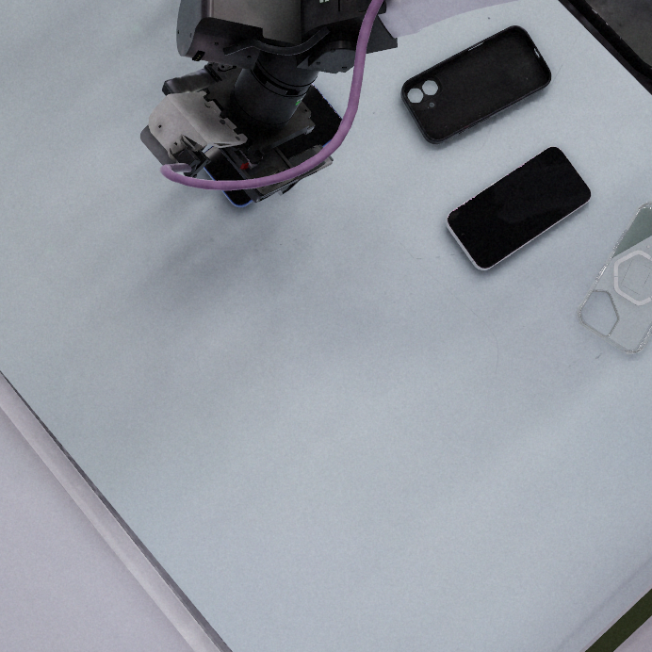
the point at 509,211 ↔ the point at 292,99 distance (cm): 28.2
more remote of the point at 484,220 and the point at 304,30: point at 484,220
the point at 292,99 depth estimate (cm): 70.3
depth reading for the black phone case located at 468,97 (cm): 88.8
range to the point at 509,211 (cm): 86.7
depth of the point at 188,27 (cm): 63.5
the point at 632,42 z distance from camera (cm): 90.6
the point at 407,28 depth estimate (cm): 60.2
